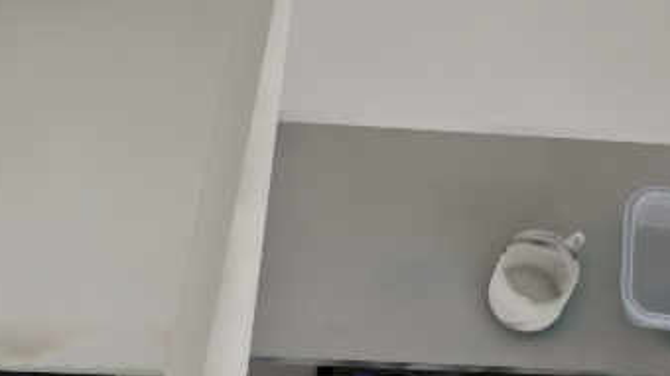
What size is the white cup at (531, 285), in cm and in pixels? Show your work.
Actual span ≈ 10.5 cm
Endpoints: (515, 328), (551, 233)
Apparent span = √((551 - 515)² + (328 - 233)²) = 102 px
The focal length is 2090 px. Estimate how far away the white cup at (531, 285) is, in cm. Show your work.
Depth = focal length · actual span / apparent span = 2090 · 10.5 / 102 = 215.1 cm
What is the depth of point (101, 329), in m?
1.94
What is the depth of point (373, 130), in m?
2.16
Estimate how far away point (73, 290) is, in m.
1.84
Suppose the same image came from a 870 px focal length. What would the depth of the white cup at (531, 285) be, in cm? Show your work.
Depth = focal length · actual span / apparent span = 870 · 10.5 / 102 = 89.6 cm
